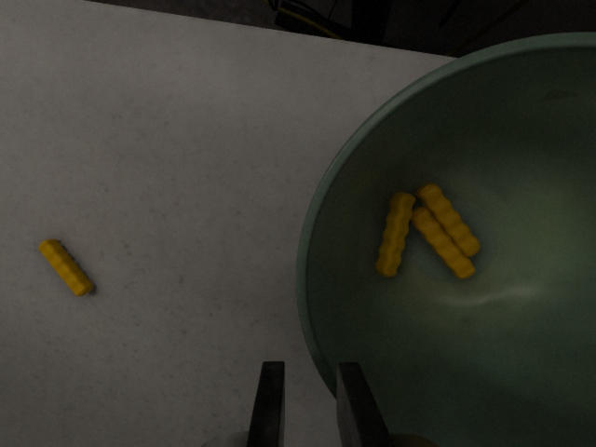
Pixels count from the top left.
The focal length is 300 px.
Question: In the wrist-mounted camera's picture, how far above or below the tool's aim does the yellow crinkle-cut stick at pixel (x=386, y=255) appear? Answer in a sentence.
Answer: That's 2.7 centimetres up, gripper frame.

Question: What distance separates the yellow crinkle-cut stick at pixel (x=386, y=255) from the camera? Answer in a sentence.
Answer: The depth is 17.2 centimetres.

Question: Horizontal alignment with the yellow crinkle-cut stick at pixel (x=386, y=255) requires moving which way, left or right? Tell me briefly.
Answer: Confirmed: right.

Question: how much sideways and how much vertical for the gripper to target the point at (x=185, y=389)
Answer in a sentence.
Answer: Move 9.4 centimetres to the left and 9.4 centimetres down.

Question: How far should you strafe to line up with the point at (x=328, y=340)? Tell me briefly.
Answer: Estimate: 0.9 centimetres to the right.

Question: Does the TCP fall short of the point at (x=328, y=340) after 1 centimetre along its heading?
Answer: Yes.

